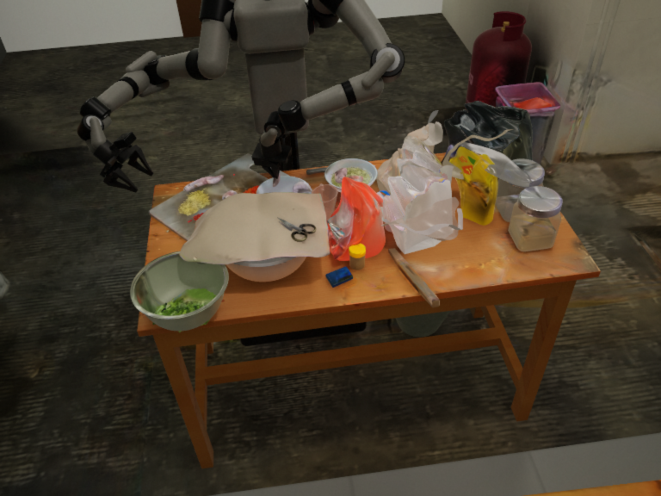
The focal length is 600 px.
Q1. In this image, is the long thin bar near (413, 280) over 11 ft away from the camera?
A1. no

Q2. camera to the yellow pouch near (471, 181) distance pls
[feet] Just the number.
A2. 5.5

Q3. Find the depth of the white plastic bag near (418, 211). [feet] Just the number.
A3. 5.3

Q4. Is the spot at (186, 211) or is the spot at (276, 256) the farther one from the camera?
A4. spot at (186, 211)

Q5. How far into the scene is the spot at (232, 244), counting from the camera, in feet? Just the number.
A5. 5.0

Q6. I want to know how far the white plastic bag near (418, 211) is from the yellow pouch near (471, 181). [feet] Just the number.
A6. 0.6

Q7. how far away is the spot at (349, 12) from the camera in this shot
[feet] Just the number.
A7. 5.1

